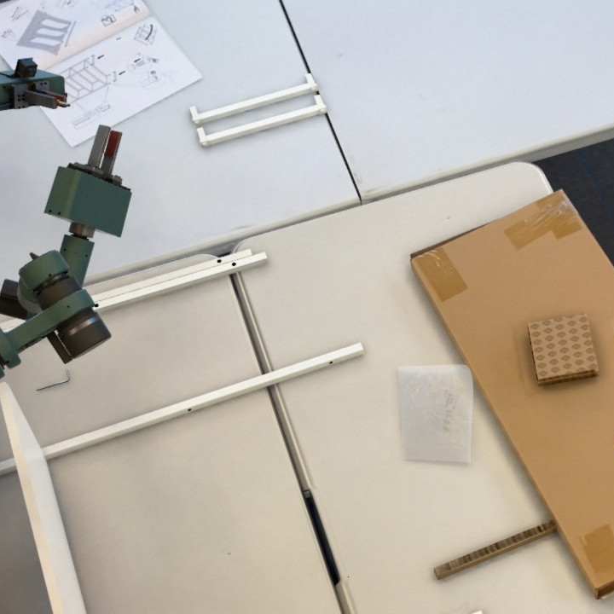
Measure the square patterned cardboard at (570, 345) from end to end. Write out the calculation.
Real span ≈ 9.9 cm
Endpoints: (533, 352), (592, 342)
Span in the image = √((592 − 533)² + (352 − 342)²) = 60 px
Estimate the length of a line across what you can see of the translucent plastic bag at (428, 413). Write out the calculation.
Real span ≈ 11.9 cm
Endpoints: (401, 413), (472, 413)
Span in the image = 472 − 401 = 71 px
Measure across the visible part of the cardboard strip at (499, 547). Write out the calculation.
Real span ≈ 20.5 cm
Endpoints: (434, 574), (555, 525)
Span in the image = √((555 − 434)² + (574 − 525)²) = 131 px
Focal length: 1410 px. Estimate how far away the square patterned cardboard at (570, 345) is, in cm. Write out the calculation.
Depth = focal length × real span / span in the image = 1410 × 9.9 / 60 = 232.7 cm
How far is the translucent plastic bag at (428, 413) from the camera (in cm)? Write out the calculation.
Depth = focal length × real span / span in the image = 1410 × 11.9 / 71 = 236.3 cm
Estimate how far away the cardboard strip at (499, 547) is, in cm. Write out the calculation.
Depth = focal length × real span / span in the image = 1410 × 20.5 / 131 = 220.6 cm
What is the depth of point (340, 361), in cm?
239.8
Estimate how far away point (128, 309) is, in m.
2.469
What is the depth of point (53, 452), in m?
2.292
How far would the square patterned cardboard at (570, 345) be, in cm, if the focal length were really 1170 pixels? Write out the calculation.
Depth = focal length × real span / span in the image = 1170 × 9.9 / 60 = 193.1 cm
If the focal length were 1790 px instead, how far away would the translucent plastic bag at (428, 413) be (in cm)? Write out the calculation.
Depth = focal length × real span / span in the image = 1790 × 11.9 / 71 = 300.0 cm
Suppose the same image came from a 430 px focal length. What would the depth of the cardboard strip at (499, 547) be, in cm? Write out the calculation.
Depth = focal length × real span / span in the image = 430 × 20.5 / 131 = 67.3 cm
